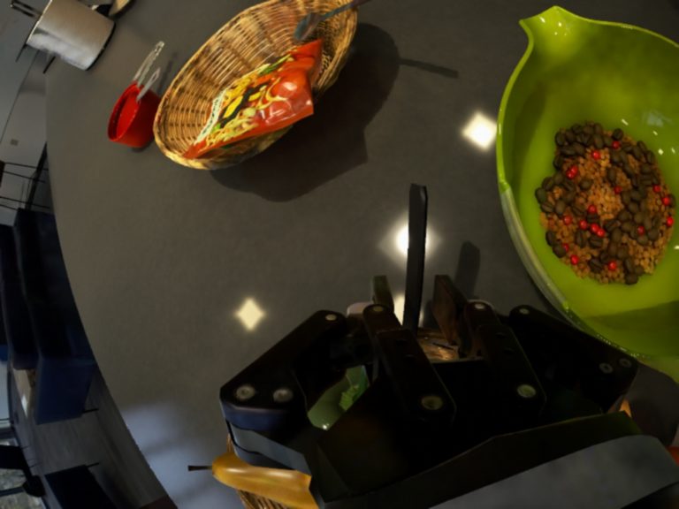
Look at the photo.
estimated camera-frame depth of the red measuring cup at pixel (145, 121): 37.0 cm
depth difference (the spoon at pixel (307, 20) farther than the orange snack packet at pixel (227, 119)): 4.8 cm
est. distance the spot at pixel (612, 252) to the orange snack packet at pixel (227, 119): 27.9 cm
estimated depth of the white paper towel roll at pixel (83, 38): 52.2 cm
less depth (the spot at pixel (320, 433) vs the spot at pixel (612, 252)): the spot at pixel (320, 433)
